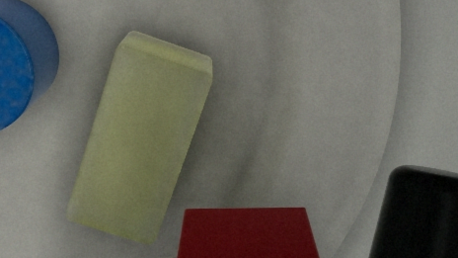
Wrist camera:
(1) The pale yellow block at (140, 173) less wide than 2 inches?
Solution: Yes
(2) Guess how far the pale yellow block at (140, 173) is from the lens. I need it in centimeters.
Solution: 12.6 centimeters
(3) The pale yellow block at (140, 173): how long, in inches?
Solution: 1.7 inches
